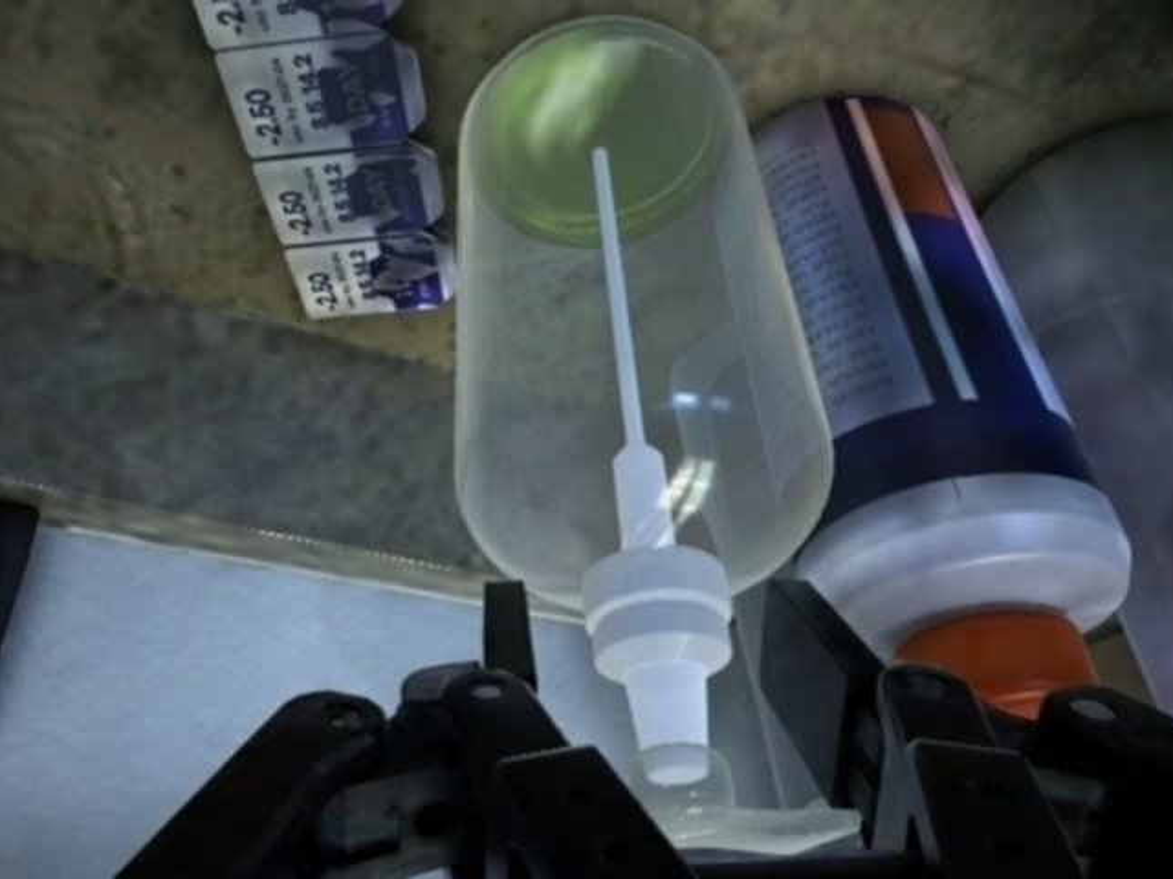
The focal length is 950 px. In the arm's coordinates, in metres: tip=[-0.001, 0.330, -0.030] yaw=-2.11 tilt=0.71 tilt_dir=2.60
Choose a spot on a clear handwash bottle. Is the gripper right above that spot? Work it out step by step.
Clear handwash bottle: at (563, 299)
Where the gripper would land: (620, 456)
Gap right in the picture ~ -0.014 m
Gap up in the picture ~ 0.033 m
Picture right, in the arm's axes = (cos(yaw), sin(yaw)) = (cos(-2.11), sin(-2.11)) = (-0.513, -0.858)
Picture up, in the arm's axes = (-sin(yaw), cos(yaw)) = (0.858, -0.513)
Move = gap right * picture right + gap up * picture up = -0.014 * (-0.513, -0.858) + 0.033 * (0.858, -0.513) = (0.035, -0.005) m
New position = tip + move = (-0.001, 0.330) + (0.035, -0.005) = (0.034, 0.325) m
Length of the move = sqrt(0.035**2 + (-0.005)**2) = 0.035 m
Lined up (within 0.02 m)? 0.035 >= 0.02, so no
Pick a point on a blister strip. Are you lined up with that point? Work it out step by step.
Blister strip: at (356, 213)
Where the gripper would land: (620, 456)
Gap right in the picture ~ -0.061 m
Gap up in the picture ~ -0.017 m (as if seen from straight overhead; perspective puts the point's pixel above the landing spot)
Picture right, in the arm's axes = (cos(yaw), sin(yaw)) = (cos(-2.11), sin(-2.11)) = (-0.513, -0.858)
Picture up, in the arm's axes = (-sin(yaw), cos(yaw)) = (0.858, -0.513)
Move = gap right * picture right + gap up * picture up = -0.061 * (-0.513, -0.858) + (-0.017) * (0.858, -0.513) = (0.017, 0.061) m
New position = tip + move = (-0.001, 0.330) + (0.017, 0.061) = (0.016, 0.391) m
Length of the move = sqrt(0.017**2 + 0.061**2) = 0.063 m
Lined up (within 0.02 m)? 0.063 >= 0.02, so no
